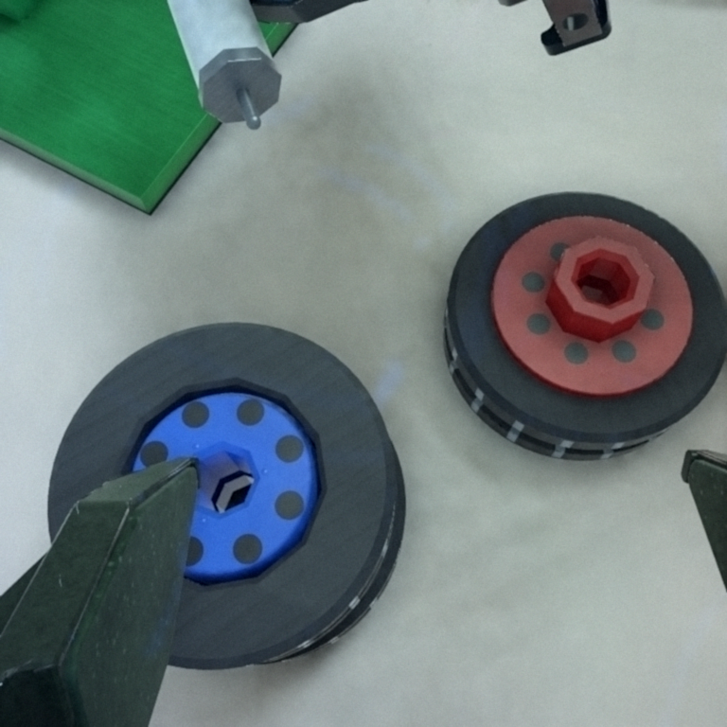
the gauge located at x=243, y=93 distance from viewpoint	15 cm.
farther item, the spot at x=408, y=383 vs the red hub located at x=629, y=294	The spot at x=408, y=383.
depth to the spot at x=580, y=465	20 cm.
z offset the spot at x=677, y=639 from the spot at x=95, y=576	10 cm.
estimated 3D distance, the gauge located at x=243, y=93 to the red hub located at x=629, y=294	10 cm.
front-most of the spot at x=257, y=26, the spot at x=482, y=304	The spot at x=257, y=26.
